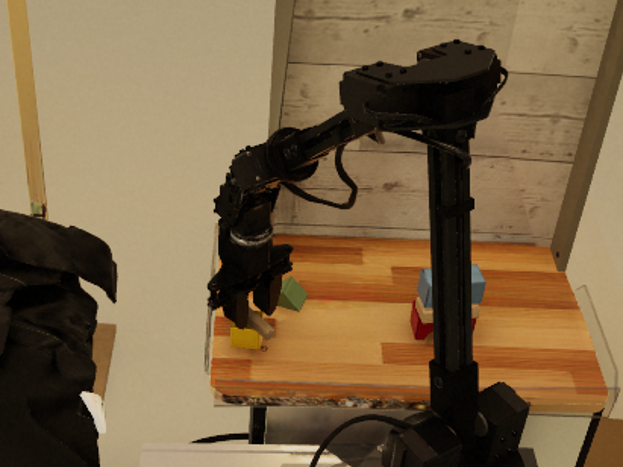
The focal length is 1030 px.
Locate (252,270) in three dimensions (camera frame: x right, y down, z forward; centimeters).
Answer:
(-5.6, 3.5, 97.3)

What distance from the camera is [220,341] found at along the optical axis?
1047mm

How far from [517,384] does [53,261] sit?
49.8cm

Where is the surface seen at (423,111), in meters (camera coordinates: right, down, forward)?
(0.072, -0.078, 0.660)

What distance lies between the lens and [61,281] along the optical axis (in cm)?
112.5

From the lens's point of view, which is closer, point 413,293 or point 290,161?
point 290,161

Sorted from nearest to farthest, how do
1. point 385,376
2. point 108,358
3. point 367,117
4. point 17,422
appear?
point 367,117 < point 17,422 < point 385,376 < point 108,358

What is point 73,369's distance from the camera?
1.02 m

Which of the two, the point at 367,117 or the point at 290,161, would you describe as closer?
the point at 367,117

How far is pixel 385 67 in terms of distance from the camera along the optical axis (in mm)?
669

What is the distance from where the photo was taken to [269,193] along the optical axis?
3.119 feet

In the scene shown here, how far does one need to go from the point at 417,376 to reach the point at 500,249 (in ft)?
0.77

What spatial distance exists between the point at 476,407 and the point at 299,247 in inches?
17.48

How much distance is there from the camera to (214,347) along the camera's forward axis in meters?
1.04

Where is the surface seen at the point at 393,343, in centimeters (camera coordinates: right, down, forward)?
(8.3, 11.2, 106.4)

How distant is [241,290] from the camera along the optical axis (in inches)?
38.25

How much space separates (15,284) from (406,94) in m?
0.58

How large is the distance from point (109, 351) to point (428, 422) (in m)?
1.07

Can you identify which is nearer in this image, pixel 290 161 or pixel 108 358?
pixel 290 161

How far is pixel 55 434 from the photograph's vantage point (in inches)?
38.21

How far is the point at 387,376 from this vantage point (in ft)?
3.37

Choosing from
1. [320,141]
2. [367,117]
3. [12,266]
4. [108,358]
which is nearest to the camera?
[367,117]
